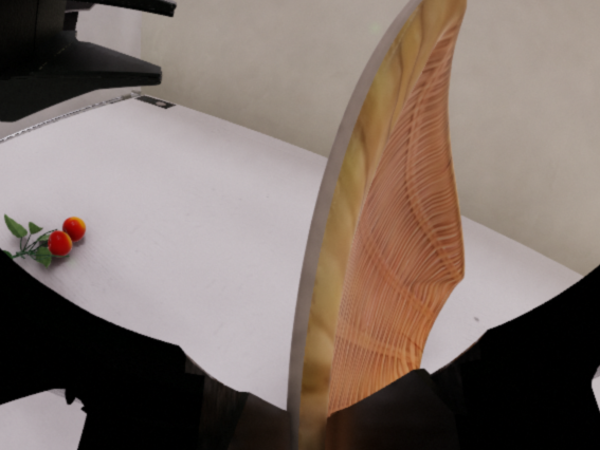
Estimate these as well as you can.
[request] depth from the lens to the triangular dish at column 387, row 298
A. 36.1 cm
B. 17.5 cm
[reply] B
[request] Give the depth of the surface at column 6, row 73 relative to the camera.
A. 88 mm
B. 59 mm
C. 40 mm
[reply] A
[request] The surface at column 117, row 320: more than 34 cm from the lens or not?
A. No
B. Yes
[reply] A
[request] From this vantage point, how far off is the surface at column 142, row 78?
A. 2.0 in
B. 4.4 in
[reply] B
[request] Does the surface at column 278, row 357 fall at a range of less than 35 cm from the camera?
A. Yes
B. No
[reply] A
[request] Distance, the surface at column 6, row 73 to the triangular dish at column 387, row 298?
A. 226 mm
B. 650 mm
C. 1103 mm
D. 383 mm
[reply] A
